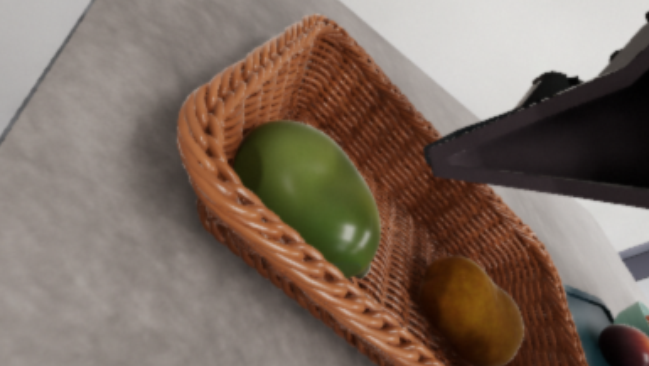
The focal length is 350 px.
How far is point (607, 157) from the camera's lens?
105 mm

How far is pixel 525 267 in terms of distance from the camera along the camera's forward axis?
313 mm

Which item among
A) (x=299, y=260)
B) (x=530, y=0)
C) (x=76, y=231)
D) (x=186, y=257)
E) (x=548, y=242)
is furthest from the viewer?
(x=548, y=242)

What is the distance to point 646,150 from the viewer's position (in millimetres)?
101

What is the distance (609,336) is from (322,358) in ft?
1.559

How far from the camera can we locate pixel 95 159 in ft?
0.515

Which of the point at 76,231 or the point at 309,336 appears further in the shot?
the point at 309,336

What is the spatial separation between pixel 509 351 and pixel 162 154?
230mm

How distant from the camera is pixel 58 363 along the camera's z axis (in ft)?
0.396

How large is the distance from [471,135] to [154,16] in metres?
0.212

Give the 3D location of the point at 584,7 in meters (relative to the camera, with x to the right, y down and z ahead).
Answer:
(0.427, -0.290, 0.537)

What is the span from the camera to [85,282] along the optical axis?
5.31 inches

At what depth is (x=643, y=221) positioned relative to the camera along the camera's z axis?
1.273m

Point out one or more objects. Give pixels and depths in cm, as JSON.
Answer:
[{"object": "dark red fruit", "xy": [629, 356], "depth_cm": 43.9}, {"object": "yellowish brown fruit", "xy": [479, 334], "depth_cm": 21.6}]

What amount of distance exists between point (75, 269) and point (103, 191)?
0.109ft

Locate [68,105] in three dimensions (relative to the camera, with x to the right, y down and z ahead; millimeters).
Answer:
(-113, -36, 160)

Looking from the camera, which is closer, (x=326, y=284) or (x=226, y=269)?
(x=326, y=284)

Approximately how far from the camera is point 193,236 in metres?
0.170
